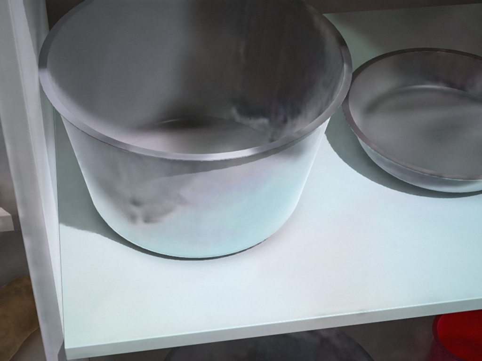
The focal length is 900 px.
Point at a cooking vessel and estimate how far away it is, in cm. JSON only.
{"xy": [133, 79], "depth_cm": 87.1}
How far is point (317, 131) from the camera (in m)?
0.716
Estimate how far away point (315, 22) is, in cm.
80.1
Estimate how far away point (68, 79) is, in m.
0.790
